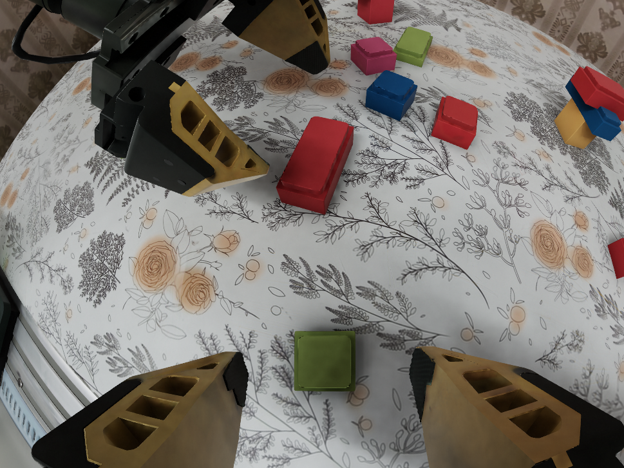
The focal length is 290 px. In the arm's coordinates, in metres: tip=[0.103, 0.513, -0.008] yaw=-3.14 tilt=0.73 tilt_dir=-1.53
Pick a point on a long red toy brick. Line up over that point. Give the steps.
Long red toy brick: pixel (319, 175)
Going straight down, the gripper lands at: (331, 360)
Gap right in the image ≈ -0.005 m
Gap up in the image ≈ 0.105 m
Image right, in the arm's axes = (cos(yaw), sin(yaw)) = (cos(-3.14), sin(-3.14)) = (-1.000, -0.002)
Image up, in the arm's axes = (-sin(yaw), cos(yaw)) = (0.002, -1.000)
Move = gap right × image right + gap up × image up = -0.005 × (-1.000, -0.002) + 0.105 × (0.002, -1.000) = (0.005, -0.105) m
New position = tip + move = (0.103, 0.513) + (0.005, -0.105) = (0.108, 0.408) m
Length of the move = √(0.005² + (-0.105)²) = 0.105 m
Lined up already (within 0.02 m)? 0.105 ≥ 0.02, so no
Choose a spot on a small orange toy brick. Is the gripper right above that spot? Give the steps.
Small orange toy brick: pixel (574, 121)
Going straight down, the gripper lands at: (331, 360)
Gap right in the image ≈ 0.241 m
Gap up in the image ≈ 0.188 m
Image right, in the arm's axes = (cos(yaw), sin(yaw)) = (cos(-3.14), sin(-3.14)) = (-1.000, -0.002)
Image up, in the arm's axes = (-sin(yaw), cos(yaw)) = (0.002, -1.000)
Move = gap right × image right + gap up × image up = 0.241 × (-1.000, -0.002) + 0.188 × (0.002, -1.000) = (-0.241, -0.188) m
New position = tip + move = (0.103, 0.513) + (-0.241, -0.188) = (-0.138, 0.325) m
Length of the move = √((-0.241)² + (-0.188)²) = 0.306 m
Lined up (within 0.02 m)? 0.306 ≥ 0.02, so no
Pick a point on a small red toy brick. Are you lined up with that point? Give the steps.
Small red toy brick: pixel (383, 5)
Going straight down, the gripper lands at: (331, 360)
Gap right in the image ≈ 0.073 m
Gap up in the image ≈ 0.357 m
Image right, in the arm's axes = (cos(yaw), sin(yaw)) = (cos(-3.14), sin(-3.14)) = (-1.000, -0.002)
Image up, in the arm's axes = (-sin(yaw), cos(yaw)) = (0.002, -1.000)
Move = gap right × image right + gap up × image up = 0.073 × (-1.000, -0.002) + 0.357 × (0.002, -1.000) = (-0.072, -0.357) m
New position = tip + move = (0.103, 0.513) + (-0.072, -0.357) = (0.031, 0.156) m
Length of the move = √((-0.072)² + (-0.357)²) = 0.364 m
Lined up (within 0.02 m)? 0.364 ≥ 0.02, so no
